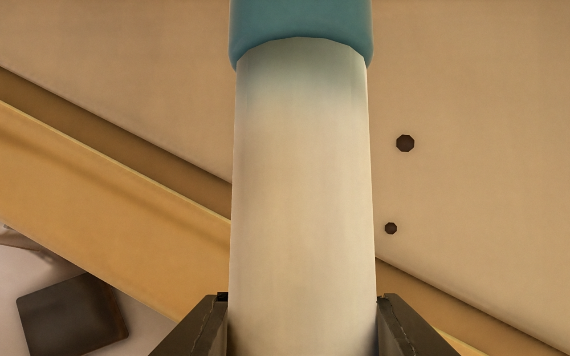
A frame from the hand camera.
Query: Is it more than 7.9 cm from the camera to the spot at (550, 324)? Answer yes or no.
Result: yes
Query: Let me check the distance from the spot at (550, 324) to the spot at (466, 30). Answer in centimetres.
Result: about 11.0 cm
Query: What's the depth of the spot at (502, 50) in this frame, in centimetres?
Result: about 18.8 cm
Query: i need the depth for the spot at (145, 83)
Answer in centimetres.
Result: about 19.4 cm
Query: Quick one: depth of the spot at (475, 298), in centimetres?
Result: about 16.7 cm
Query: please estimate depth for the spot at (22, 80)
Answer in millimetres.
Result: about 204 mm
